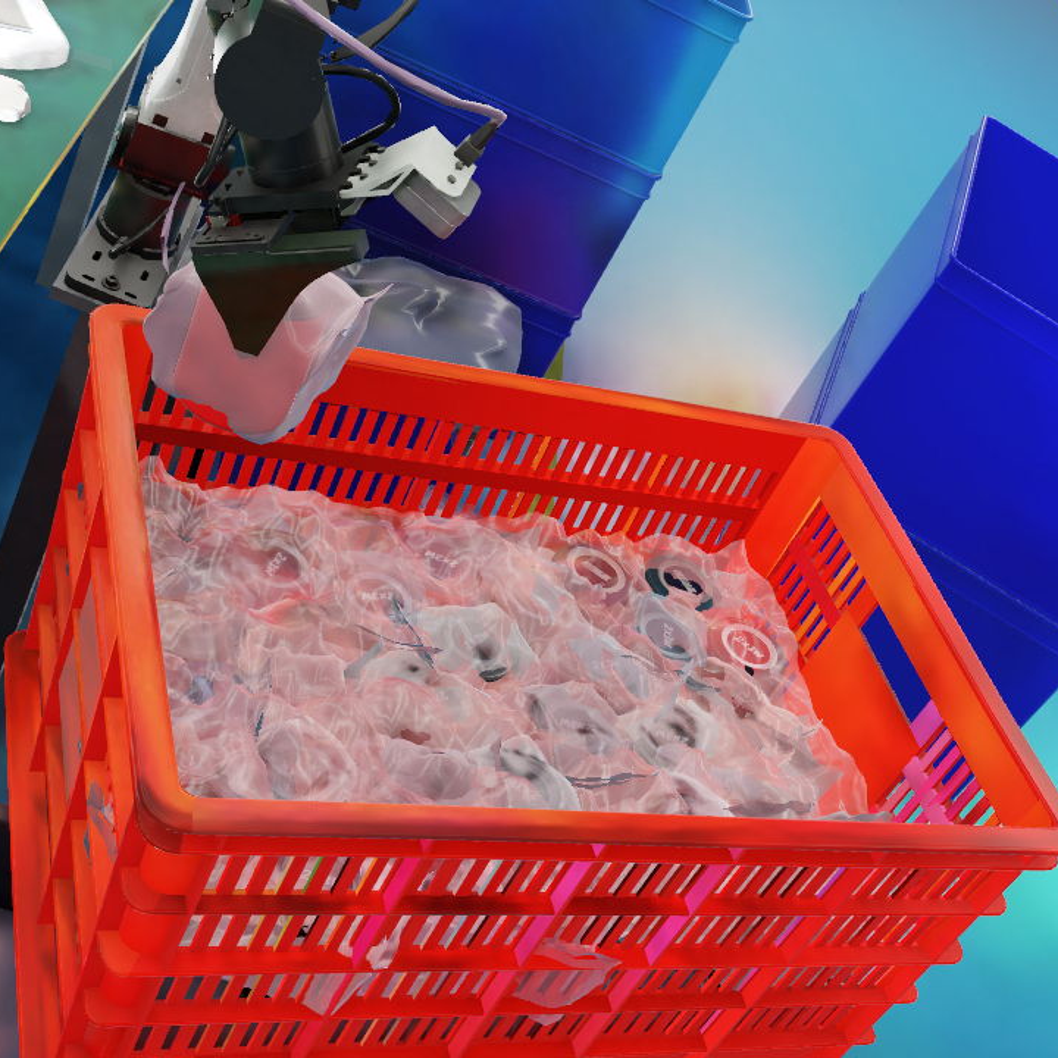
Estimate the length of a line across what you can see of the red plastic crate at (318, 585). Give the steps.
Real size ~ 81.0 cm
Edge pixels: (4, 681), (991, 681)
Size in the image = 991 - 4 = 987 px
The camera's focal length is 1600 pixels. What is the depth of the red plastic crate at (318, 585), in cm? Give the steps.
Distance = focal length * real size / size in the image = 1600 * 81.0 / 987 = 131.3 cm
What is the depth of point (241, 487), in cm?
129.5
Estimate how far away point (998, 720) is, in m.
1.224
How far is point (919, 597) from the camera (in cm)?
131.9
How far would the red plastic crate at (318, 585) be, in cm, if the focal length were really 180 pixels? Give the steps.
Distance = focal length * real size / size in the image = 180 * 81.0 / 987 = 14.8 cm
